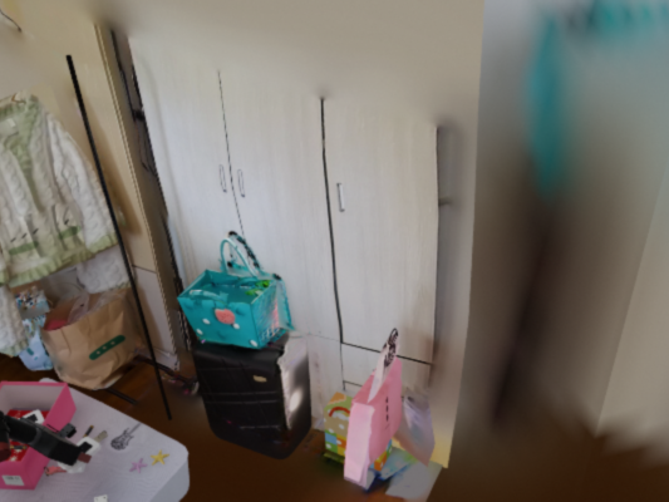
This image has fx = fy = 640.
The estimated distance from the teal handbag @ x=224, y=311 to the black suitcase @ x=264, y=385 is 29 centimetres.
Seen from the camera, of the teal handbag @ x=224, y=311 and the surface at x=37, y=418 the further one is the teal handbag @ x=224, y=311.
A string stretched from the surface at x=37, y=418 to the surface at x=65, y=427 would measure 28 centimetres.
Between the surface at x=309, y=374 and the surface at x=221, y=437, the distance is 44 centimetres.
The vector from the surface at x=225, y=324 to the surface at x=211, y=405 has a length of 38 centimetres.
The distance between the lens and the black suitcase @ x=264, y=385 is 220 centimetres.
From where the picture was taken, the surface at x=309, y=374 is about 235 centimetres away.
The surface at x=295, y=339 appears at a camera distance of 226 centimetres.
